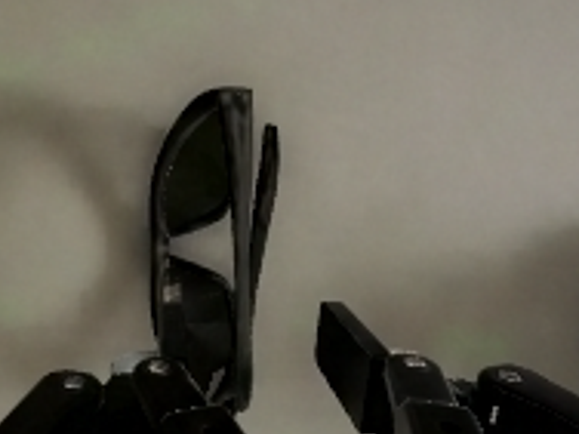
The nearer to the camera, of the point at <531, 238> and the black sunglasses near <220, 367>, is the black sunglasses near <220, 367>.
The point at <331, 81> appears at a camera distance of 23.6 centimetres.
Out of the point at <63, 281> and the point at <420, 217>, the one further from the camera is the point at <420, 217>.
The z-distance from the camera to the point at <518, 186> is 27.2 centimetres.
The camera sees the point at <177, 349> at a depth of 12.6 centimetres.
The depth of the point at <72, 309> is 22.8 centimetres.
